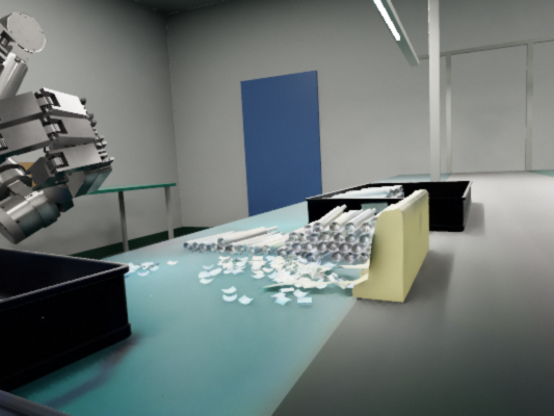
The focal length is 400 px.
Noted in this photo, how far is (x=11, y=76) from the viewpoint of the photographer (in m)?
0.858

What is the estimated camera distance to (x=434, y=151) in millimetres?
1741

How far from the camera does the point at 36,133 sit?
0.432 meters

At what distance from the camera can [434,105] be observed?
5.639 feet

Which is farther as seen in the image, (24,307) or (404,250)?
(404,250)

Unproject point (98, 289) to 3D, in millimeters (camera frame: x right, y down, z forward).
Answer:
(-136, 63, 313)

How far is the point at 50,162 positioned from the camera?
456 millimetres

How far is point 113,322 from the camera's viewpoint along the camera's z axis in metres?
0.325

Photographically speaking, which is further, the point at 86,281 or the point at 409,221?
the point at 409,221

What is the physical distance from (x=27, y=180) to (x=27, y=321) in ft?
1.769

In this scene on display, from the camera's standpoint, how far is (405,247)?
15.20 inches

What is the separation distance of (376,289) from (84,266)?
0.891 feet

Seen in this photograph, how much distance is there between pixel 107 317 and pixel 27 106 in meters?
0.259

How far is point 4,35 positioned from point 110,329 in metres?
0.328

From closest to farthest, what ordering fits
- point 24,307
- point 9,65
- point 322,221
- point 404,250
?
point 24,307
point 404,250
point 322,221
point 9,65

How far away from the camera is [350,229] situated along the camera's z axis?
1.791ft

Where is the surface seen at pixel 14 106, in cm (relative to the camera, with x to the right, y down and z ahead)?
(-27.3, -10.6, 42.9)
